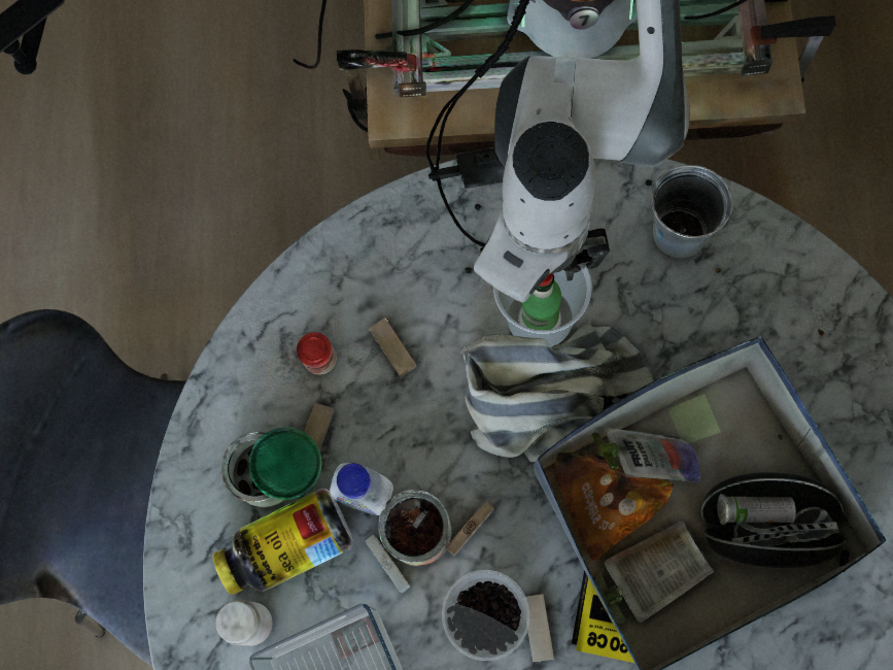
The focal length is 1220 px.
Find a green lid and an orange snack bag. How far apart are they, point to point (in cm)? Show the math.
Green lid: at (275, 469), depth: about 147.9 cm
Orange snack bag: at (592, 480), depth: about 145.0 cm
Gap in the image plane: about 38.1 cm
Depth gap = 147.9 - 145.0 = 2.9 cm
Straight-line distance = sqrt(gap in the image plane^2 + depth gap^2) = sqrt(38.1^2 + 2.9^2) = 38.2 cm
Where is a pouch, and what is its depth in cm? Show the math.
Location: (654, 563)
Edge pixels: (634, 545), (669, 603)
Span in pixels = sqrt((669 - 634)^2 + (603 - 545)^2) = 68 px
Real span: about 7.7 cm
Distance from the camera = focal length * real span / span in pixels = 1220 * 7.7 / 68 = 138.1 cm
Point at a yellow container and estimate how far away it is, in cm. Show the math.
Location: (285, 536)
Edge pixels: (230, 570), (342, 515)
Span in pixels = sqrt((342 - 230)^2 + (570 - 515)^2) = 125 px
Real span: about 14.8 cm
Distance from the camera = focal length * real span / span in pixels = 1220 * 14.8 / 125 = 144.4 cm
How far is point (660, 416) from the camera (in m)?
1.529
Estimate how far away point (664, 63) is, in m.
1.123
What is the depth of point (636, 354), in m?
1.551
